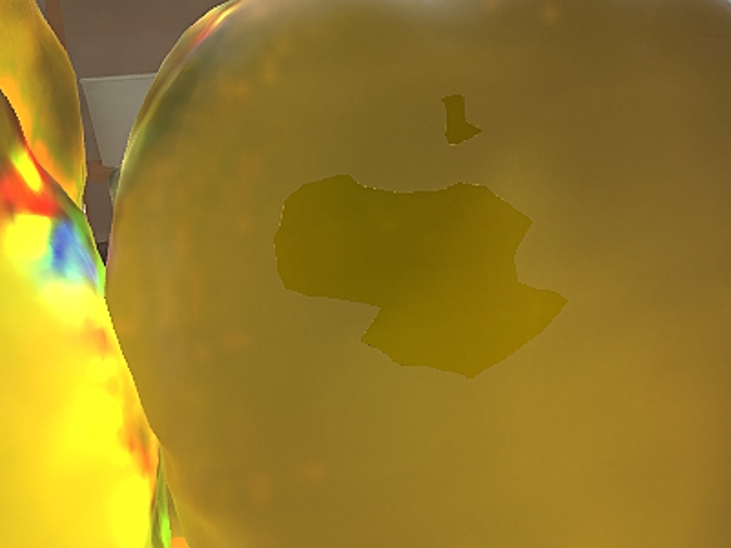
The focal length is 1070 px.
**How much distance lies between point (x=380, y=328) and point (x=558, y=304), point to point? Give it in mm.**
About 55 millimeters

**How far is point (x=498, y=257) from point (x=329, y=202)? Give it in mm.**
About 52 millimeters

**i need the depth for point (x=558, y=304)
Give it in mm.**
About 314 millimeters

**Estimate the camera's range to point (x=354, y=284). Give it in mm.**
About 296 millimeters

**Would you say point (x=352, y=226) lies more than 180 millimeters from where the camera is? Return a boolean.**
True

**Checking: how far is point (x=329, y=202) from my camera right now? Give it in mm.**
About 289 millimeters

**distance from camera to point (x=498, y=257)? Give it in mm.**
About 304 millimeters

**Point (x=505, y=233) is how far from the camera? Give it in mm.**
About 304 millimeters

